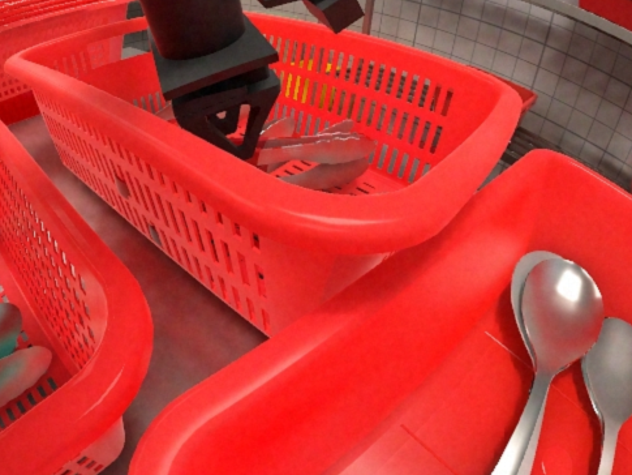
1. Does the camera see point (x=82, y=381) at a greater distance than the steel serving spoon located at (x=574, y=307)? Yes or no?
No.
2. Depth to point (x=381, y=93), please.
Approximately 380 mm.
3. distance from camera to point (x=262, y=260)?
Approximately 180 mm.
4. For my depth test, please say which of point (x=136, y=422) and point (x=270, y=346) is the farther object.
Point (x=136, y=422).
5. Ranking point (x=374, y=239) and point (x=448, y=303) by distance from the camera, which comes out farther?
Point (x=448, y=303).
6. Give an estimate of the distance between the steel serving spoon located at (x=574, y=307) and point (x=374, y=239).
Approximately 269 mm.
